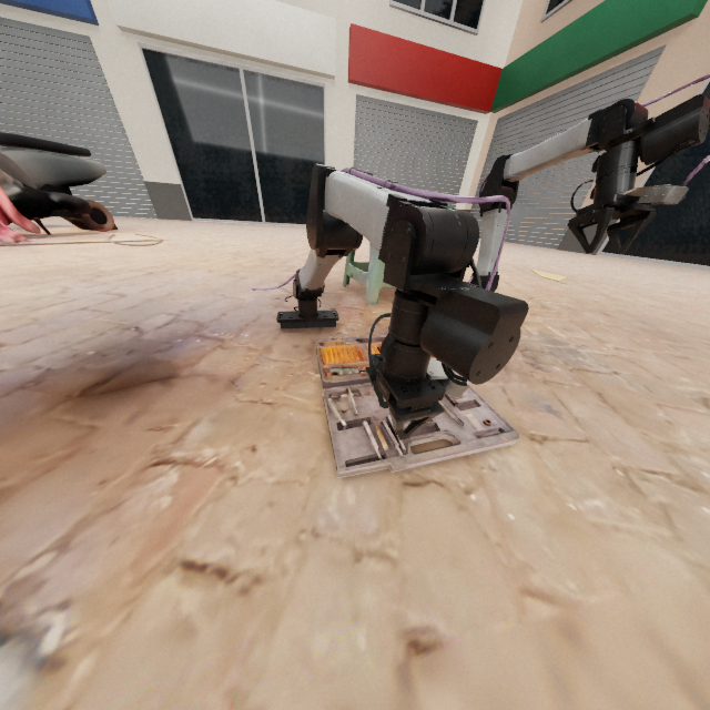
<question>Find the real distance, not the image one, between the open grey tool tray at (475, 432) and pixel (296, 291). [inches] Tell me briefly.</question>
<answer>roughly 22.1 in</answer>
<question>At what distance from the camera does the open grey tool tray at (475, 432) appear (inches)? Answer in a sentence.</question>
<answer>Its depth is about 15.4 in.</answer>
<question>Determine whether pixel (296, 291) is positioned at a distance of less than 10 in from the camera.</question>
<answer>no</answer>
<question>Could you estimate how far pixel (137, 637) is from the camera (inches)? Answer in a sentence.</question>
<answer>Its depth is about 7.7 in.</answer>
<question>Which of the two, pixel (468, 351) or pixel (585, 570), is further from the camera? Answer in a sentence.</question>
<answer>Pixel (585, 570) is deeper.</answer>
